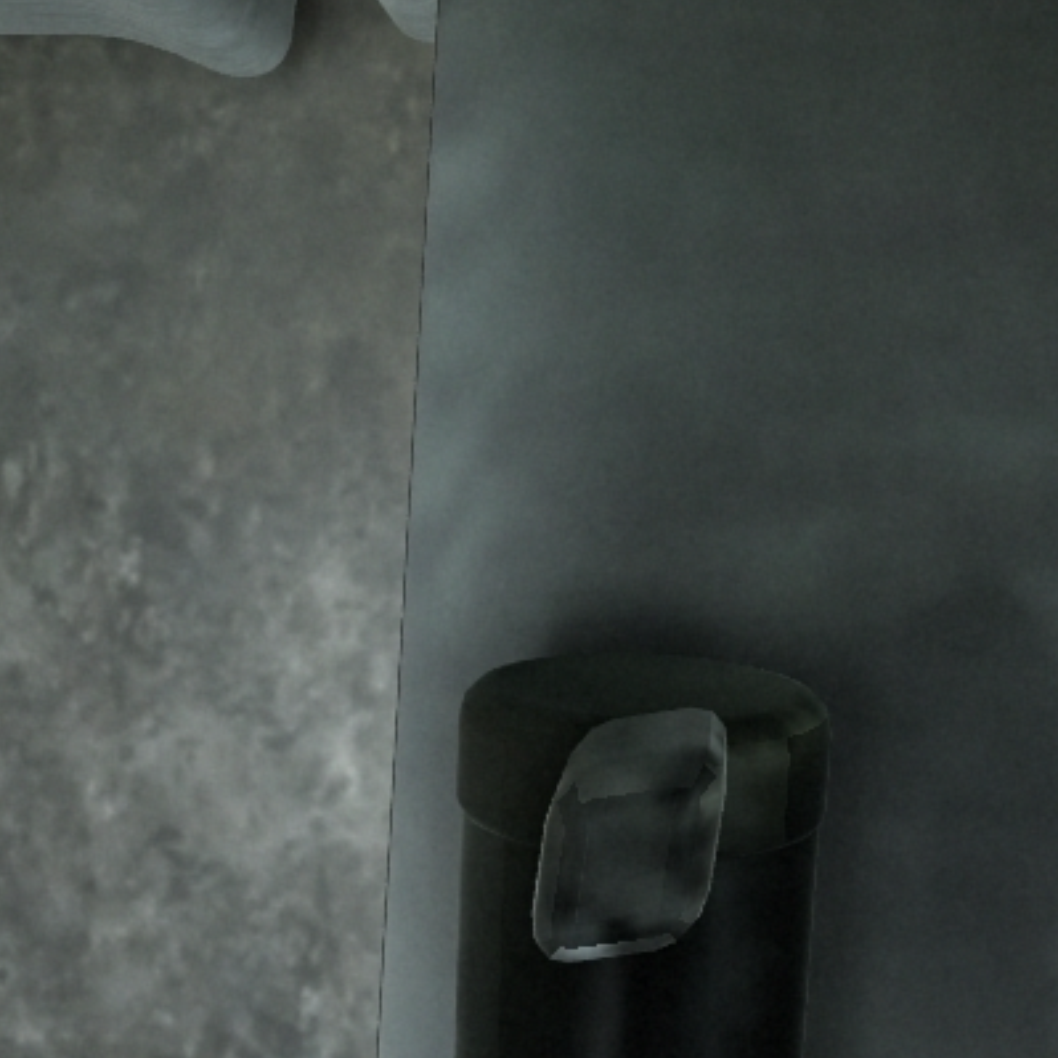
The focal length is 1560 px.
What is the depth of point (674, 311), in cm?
18.6
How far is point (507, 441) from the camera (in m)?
0.188
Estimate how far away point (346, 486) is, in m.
1.152
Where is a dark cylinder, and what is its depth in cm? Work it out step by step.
Pixel: (658, 1006)
Edge pixels: (458, 934), (810, 939)
Size in the image = sqrt((810 - 458)**2 + (939 - 934)**2) = 352 px
Actual size ~ 3.7 cm
Distance = focal length * actual size / size in the image = 1560 * 3.7 / 352 = 16.4 cm
